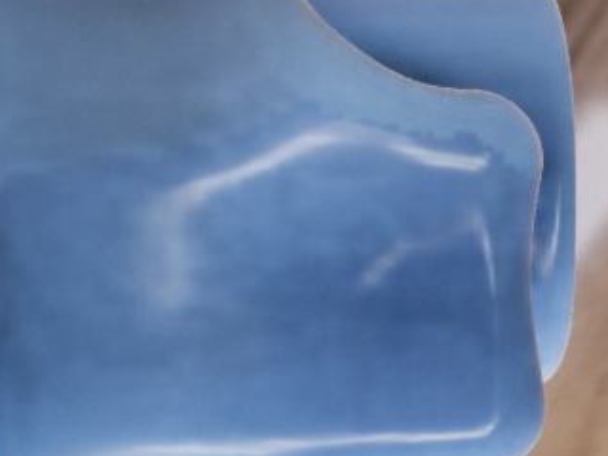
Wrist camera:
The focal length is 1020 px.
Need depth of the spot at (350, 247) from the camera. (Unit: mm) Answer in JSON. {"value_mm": 63}
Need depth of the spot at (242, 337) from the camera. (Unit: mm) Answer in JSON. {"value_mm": 63}
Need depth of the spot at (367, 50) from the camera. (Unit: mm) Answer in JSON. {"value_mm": 81}
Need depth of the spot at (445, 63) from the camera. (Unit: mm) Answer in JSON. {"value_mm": 79}
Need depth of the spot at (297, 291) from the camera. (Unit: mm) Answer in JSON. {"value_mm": 63}
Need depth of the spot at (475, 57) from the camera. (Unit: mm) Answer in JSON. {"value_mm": 79}
